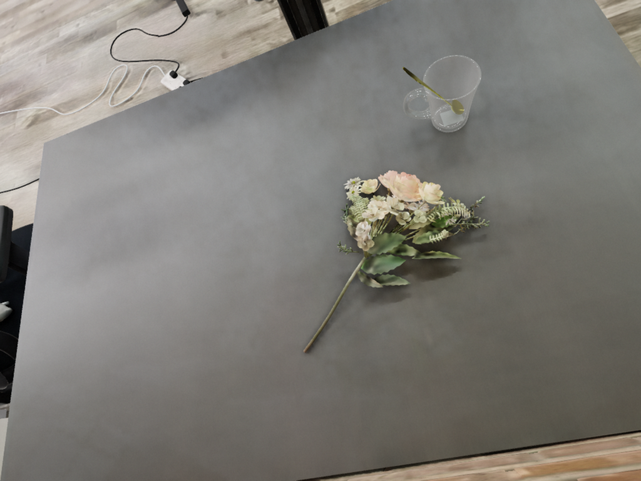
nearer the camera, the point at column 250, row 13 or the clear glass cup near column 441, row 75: The clear glass cup near column 441, row 75
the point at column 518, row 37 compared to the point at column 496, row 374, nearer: The point at column 496, row 374
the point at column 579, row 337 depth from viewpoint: 48.2 cm
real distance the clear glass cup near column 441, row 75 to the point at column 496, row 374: 45.1 cm
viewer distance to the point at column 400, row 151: 64.2 cm
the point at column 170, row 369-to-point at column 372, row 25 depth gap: 11.1 cm
